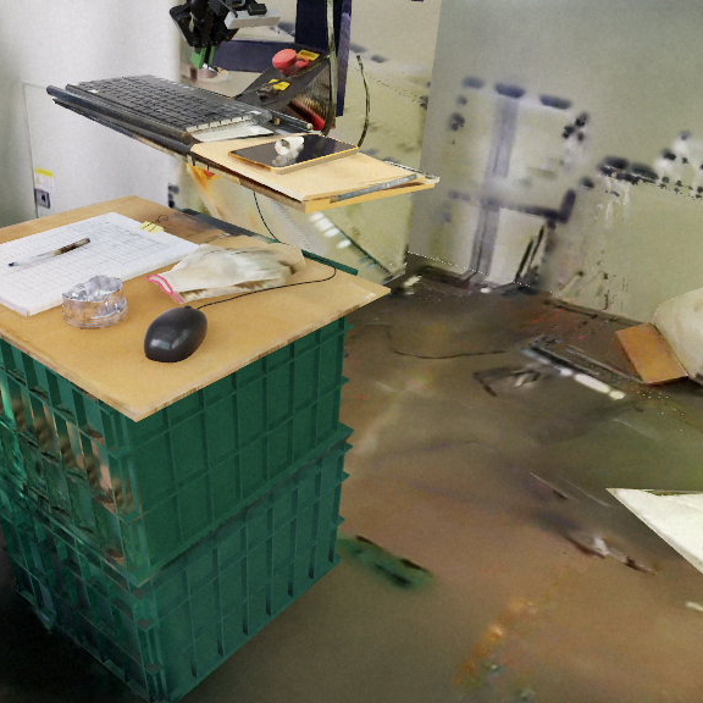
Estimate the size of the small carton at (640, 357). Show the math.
Physical size: about 18.1 cm
Endpoints: (620, 329), (659, 383)
Apparent size = sqrt((659 - 620)^2 + (383 - 329)^2) = 67 px
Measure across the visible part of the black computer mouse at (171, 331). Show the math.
Physical size: about 5.8 cm
Endpoints: (157, 317), (192, 352)
Apparent size = sqrt((192 - 157)^2 + (352 - 317)^2) = 49 px
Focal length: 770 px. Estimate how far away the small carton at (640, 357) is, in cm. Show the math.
Distance = focal length * physical size / apparent size = 770 * 18.1 / 67 = 208.0 cm
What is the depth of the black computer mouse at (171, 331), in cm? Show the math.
Distance = focal length * physical size / apparent size = 770 * 5.8 / 49 = 91.1 cm
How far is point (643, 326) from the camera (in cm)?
218.9
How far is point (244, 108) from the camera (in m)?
1.10
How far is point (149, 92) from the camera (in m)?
1.16
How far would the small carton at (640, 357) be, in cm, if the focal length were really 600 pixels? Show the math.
Distance = focal length * physical size / apparent size = 600 * 18.1 / 67 = 162.1 cm
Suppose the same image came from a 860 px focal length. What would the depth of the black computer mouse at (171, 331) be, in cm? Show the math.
Distance = focal length * physical size / apparent size = 860 * 5.8 / 49 = 101.8 cm
